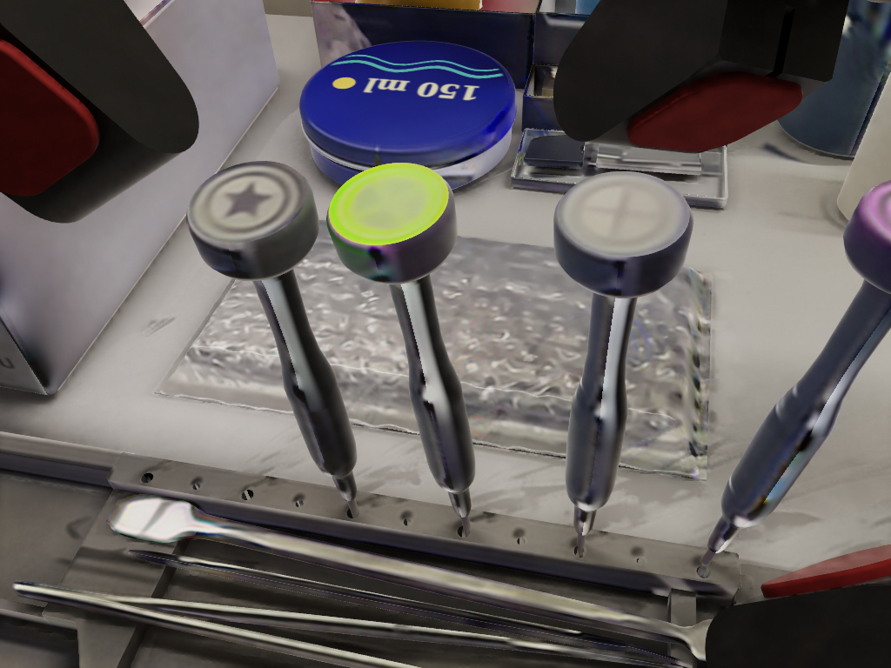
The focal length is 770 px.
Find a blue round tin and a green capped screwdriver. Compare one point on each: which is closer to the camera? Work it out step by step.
Blue round tin: pixel (382, 120), depth: about 31.8 cm
Green capped screwdriver: pixel (405, 228), depth: about 11.1 cm
Comparison: 11.1 < 31.8
Answer: green capped screwdriver
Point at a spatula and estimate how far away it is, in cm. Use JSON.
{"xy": [157, 512], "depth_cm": 21.1}
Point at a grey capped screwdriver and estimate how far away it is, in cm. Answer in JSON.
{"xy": [255, 205], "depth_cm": 11.6}
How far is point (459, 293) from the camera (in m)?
0.263
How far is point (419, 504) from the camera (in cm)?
20.6
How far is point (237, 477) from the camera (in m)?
0.214
